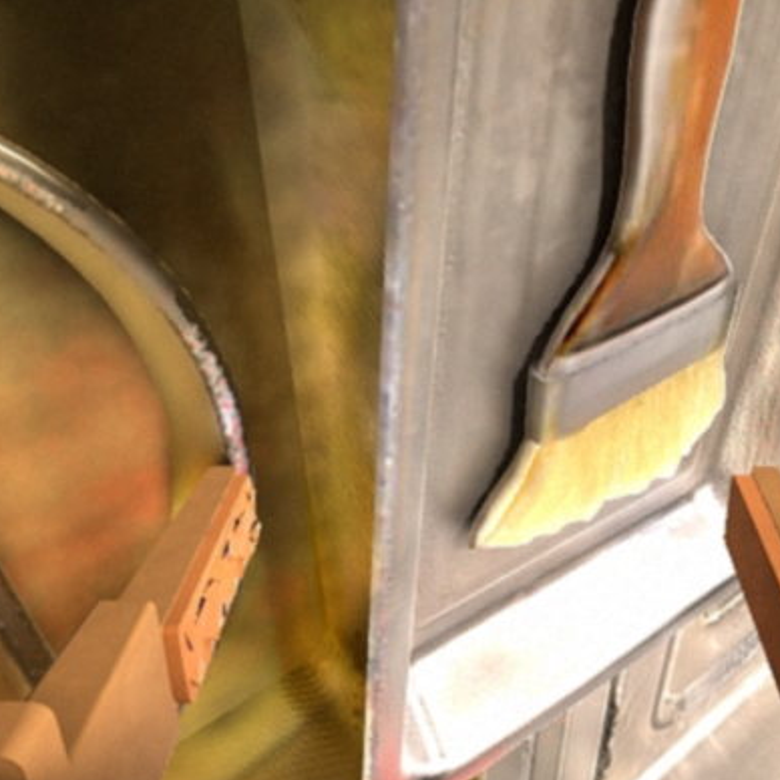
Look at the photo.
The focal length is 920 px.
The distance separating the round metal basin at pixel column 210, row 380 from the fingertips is 7.0 inches.
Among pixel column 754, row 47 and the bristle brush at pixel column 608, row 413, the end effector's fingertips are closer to the bristle brush at pixel column 608, row 413.
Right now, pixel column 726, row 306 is 6.1 inches from the gripper tips.
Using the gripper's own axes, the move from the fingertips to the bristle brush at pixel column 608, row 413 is 1.2 inches right, 1.7 inches down and 4.3 inches forward.
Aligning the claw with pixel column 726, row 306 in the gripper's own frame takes 2.7 inches right and 0.9 inches down.
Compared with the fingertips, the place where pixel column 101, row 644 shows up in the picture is lower.
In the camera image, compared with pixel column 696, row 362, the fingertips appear lower.
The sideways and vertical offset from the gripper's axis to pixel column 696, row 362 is 2.4 inches right and 1.5 inches down.
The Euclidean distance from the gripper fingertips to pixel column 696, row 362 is 6.0 inches.
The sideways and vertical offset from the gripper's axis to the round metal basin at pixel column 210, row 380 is 3.6 inches left and 2.0 inches down.
